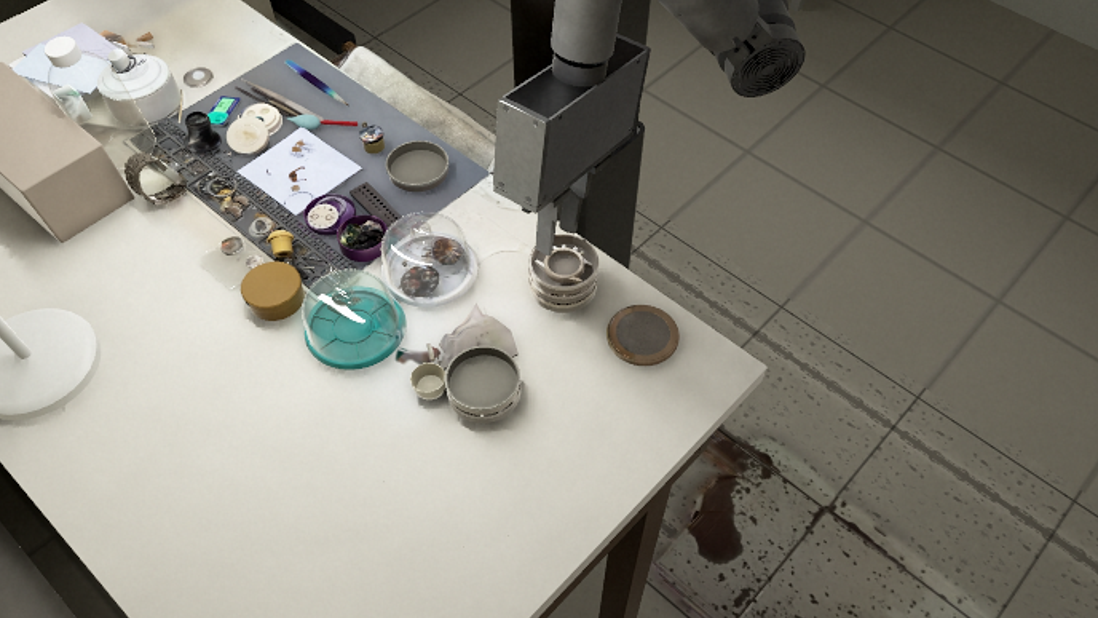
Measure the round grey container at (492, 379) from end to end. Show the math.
Physical size ≈ 6.9 cm
Opposite edges: (445, 380), (520, 380)
Size in pixels = 520 - 445 = 75 px
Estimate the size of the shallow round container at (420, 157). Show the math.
Physical size ≈ 6.8 cm
Opposite edges: (386, 166), (448, 166)
Size in pixels = 448 - 386 = 62 px
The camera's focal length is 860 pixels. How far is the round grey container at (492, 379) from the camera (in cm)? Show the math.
Distance from the camera = focal length × physical size / size in pixels = 860 × 6.9 / 75 = 79.1 cm
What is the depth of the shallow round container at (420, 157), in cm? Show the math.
Distance from the camera = focal length × physical size / size in pixels = 860 × 6.8 / 62 = 94.3 cm
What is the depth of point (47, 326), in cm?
82.5
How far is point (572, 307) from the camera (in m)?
0.852
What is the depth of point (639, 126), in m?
1.344
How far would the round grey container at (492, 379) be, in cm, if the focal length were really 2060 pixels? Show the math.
Distance from the camera = focal length × physical size / size in pixels = 2060 × 6.9 / 75 = 189.5 cm
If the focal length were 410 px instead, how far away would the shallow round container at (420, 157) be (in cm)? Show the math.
Distance from the camera = focal length × physical size / size in pixels = 410 × 6.8 / 62 = 45.0 cm
